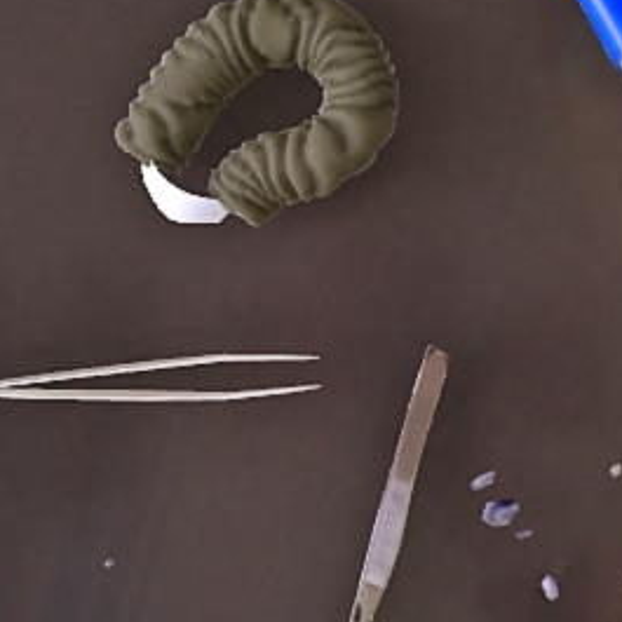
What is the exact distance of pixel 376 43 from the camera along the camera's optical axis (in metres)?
0.195

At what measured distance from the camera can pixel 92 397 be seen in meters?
0.215

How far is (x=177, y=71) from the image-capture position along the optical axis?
19.7 cm

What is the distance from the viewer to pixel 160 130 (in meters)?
0.200

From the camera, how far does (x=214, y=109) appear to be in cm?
20.4

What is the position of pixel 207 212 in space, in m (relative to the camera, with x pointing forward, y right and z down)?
(0.205, -0.022, -0.021)

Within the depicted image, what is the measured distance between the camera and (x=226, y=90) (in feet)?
0.666

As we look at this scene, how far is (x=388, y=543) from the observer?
0.215m

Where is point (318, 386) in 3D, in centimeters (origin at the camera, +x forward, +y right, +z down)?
(21.2, 0.3, 1.8)

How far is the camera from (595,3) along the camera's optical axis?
0.616 feet
